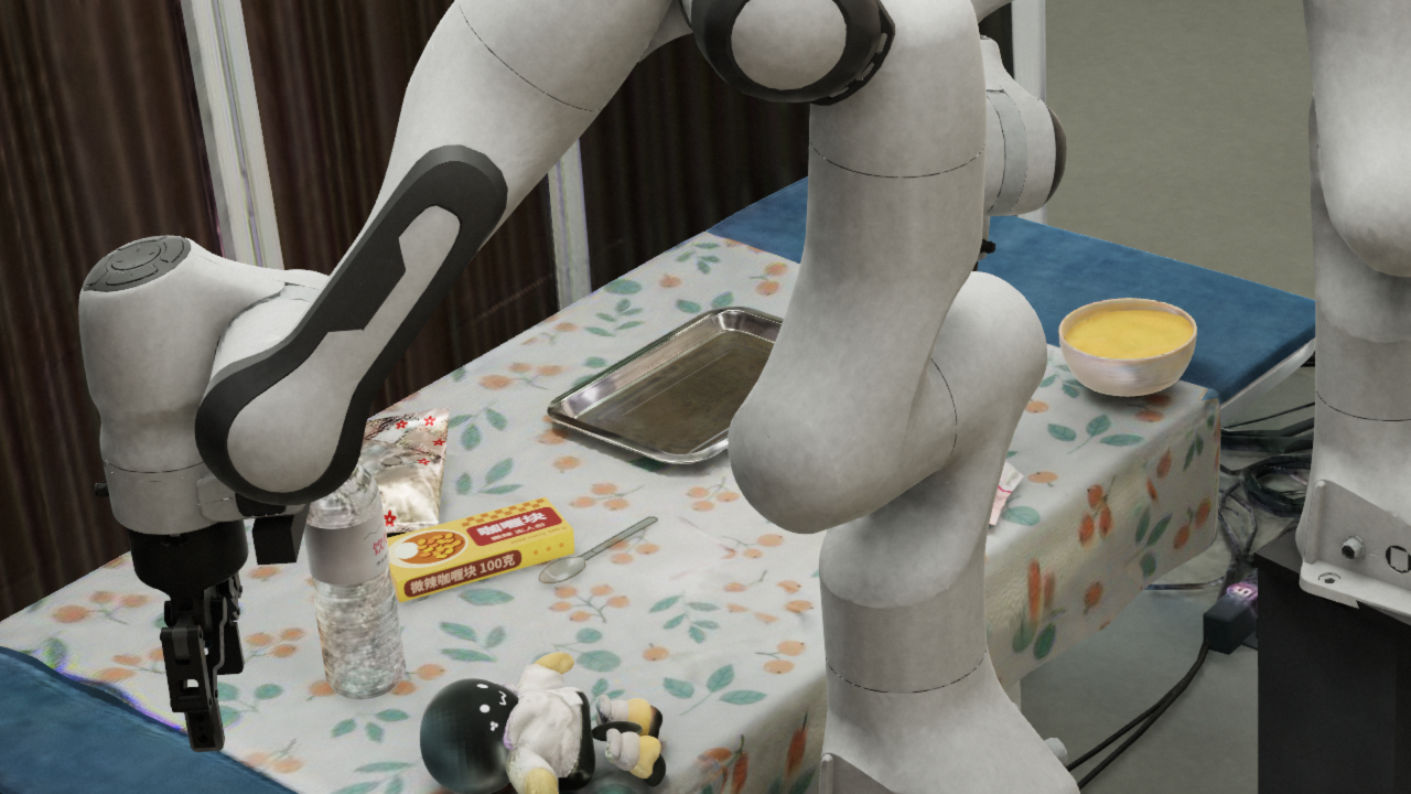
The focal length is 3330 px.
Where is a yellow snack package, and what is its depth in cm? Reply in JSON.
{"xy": [527, 536], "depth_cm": 267.8}
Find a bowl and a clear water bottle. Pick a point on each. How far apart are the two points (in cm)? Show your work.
Bowl: pixel (1138, 330), depth ~ 286.0 cm
Clear water bottle: pixel (344, 583), depth ~ 247.0 cm
Gap across the image ~ 66.9 cm
Depth gap = 286.0 - 247.0 = 39.0 cm
Total distance = sqrt(gap across the image**2 + depth gap**2) = sqrt(66.9**2 + 39.0**2) = 77.4 cm
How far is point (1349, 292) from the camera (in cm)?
246.9
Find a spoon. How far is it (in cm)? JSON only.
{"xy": [566, 565], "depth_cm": 267.3}
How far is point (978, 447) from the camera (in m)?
2.17
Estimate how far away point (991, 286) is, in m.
2.20
